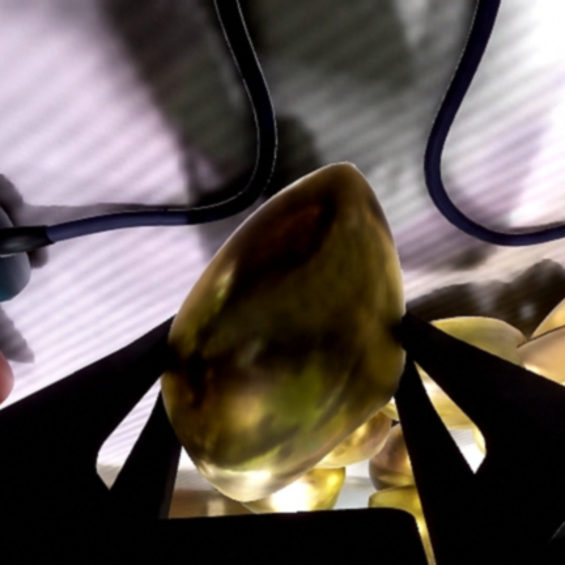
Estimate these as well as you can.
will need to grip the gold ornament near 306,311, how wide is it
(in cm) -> Roughly 8.0 cm.
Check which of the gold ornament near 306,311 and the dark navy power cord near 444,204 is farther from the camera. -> I think the dark navy power cord.
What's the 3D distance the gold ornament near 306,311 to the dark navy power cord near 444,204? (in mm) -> About 73 mm apart.
